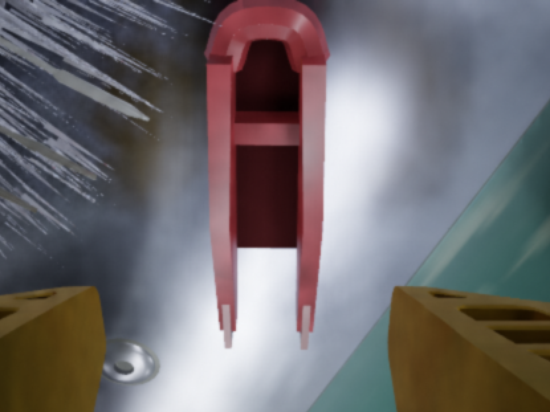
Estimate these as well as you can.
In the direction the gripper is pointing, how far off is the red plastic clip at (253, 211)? The red plastic clip at (253, 211): 1.6 centimetres.
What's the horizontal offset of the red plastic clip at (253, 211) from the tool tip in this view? 0.1 centimetres right to line up with the red plastic clip at (253, 211).
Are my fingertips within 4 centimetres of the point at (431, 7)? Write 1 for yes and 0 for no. 0
